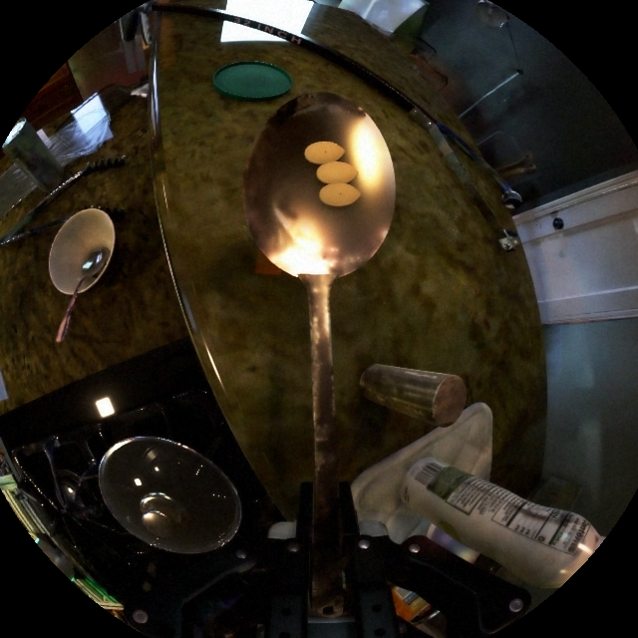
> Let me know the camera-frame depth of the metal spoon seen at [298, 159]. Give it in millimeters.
106mm
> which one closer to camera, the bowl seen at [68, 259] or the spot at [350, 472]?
the spot at [350, 472]
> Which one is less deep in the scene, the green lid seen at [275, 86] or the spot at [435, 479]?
the spot at [435, 479]
